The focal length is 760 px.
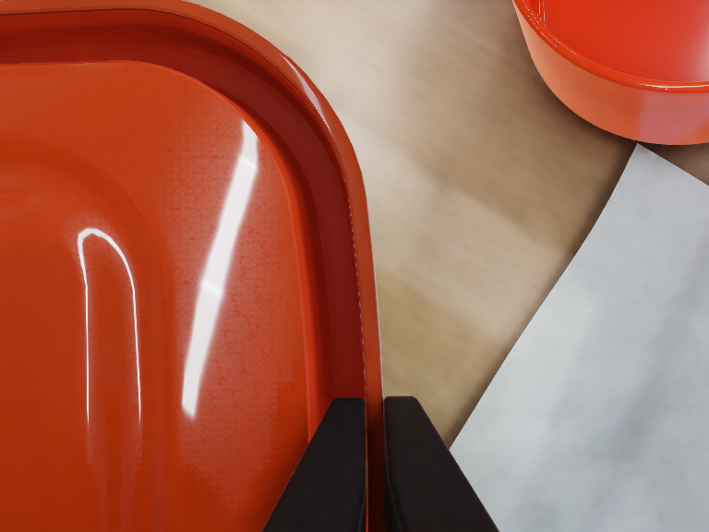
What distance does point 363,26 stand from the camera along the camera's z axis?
0.19 meters

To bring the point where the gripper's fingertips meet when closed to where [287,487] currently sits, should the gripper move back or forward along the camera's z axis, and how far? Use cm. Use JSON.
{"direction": "back", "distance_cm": 2.0}

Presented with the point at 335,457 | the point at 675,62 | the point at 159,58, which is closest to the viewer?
the point at 335,457

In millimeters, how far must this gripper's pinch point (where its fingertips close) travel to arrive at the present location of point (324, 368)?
10

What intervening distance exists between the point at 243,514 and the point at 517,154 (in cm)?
11.6

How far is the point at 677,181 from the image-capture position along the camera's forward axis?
17.0 cm

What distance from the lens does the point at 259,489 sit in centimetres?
9.6

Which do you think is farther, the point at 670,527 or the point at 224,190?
the point at 670,527

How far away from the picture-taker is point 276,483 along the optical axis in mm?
95

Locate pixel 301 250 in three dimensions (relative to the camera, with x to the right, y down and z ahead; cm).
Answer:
(-0.7, -0.2, 9.8)

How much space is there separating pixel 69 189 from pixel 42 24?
25 millimetres

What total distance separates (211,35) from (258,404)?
50mm

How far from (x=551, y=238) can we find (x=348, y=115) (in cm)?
5.8

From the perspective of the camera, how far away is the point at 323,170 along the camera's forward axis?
4.21 inches

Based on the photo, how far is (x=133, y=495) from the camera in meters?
0.10

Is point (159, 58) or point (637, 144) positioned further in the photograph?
point (637, 144)

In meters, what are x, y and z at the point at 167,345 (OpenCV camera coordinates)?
(-0.024, 0.010, 0.098)

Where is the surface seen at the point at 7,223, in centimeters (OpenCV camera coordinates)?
(-4.6, -0.6, 10.1)

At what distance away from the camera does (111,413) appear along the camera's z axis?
0.10 meters

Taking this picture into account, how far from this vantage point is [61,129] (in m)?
0.10

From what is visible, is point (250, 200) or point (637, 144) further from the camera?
point (637, 144)

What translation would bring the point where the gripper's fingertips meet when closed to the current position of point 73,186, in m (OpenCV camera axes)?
(-0.040, -0.031, 0.003)

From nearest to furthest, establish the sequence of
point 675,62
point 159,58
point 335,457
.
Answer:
point 335,457, point 159,58, point 675,62

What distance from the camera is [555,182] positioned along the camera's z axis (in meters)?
0.18

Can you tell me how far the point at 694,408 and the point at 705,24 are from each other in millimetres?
85

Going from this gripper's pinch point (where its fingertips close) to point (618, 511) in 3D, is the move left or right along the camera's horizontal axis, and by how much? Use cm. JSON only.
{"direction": "right", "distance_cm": 5.8}
